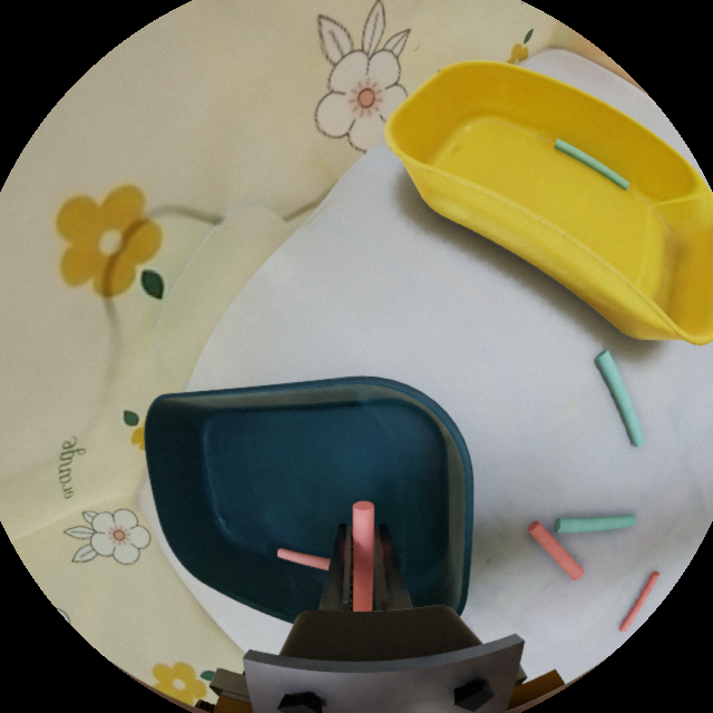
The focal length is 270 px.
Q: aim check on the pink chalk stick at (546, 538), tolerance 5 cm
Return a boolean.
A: false
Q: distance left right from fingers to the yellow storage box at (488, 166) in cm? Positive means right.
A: 10.2
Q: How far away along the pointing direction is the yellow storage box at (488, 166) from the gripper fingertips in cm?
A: 4.3
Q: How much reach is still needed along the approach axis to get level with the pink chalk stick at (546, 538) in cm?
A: 0.9
